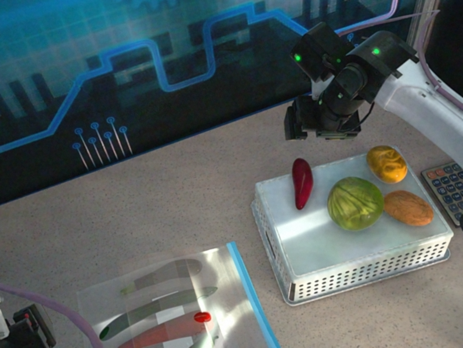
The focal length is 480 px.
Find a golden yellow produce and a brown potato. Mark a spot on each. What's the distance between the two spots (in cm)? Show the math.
Golden yellow produce: pixel (385, 170), depth: about 90.2 cm
Brown potato: pixel (399, 209), depth: about 86.1 cm
Gap in the image plane: about 7.0 cm
Depth gap = 90.2 - 86.1 = 4.1 cm
Distance = sqrt(gap in the image plane^2 + depth gap^2) = sqrt(7.0^2 + 4.1^2) = 8.1 cm
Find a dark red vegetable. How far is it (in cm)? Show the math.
Pixel: (299, 176)
Opposite edges: (293, 184), (313, 182)
Span in pixels = sqrt((313 - 293)^2 + (184 - 182)^2) = 20 px
True span: about 3.9 cm
Depth = focal length * true span / span in pixels = 480 * 3.9 / 20 = 93.6 cm
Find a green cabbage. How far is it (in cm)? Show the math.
Pixel: (343, 204)
Opposite edges: (328, 195), (381, 213)
Span in pixels = sqrt((381 - 328)^2 + (213 - 195)^2) = 56 px
True span: about 9.8 cm
Depth = focal length * true span / span in pixels = 480 * 9.8 / 56 = 84.0 cm
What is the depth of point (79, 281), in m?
0.97
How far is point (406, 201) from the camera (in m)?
0.86
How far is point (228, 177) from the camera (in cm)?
109.3
